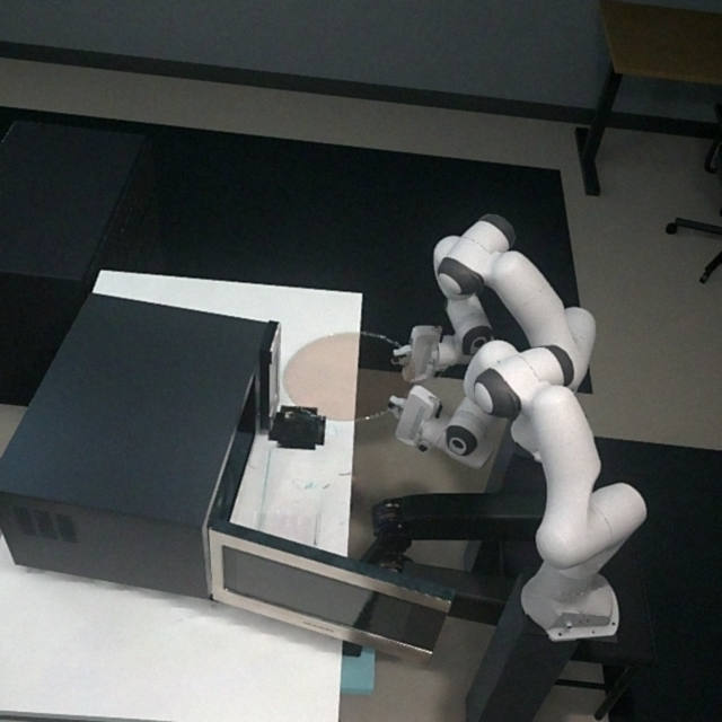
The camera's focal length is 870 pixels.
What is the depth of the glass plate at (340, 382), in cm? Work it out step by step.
Actual size ≈ 36.6 cm
Opposite edges: (282, 376), (414, 376)
Size in pixels = 414 - 282 = 132 px
Depth = focal length · actual size / size in pixels = 870 · 36.6 / 132 = 241.2 cm
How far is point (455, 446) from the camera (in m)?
2.16
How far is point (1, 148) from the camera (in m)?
3.14
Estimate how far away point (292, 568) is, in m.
1.73
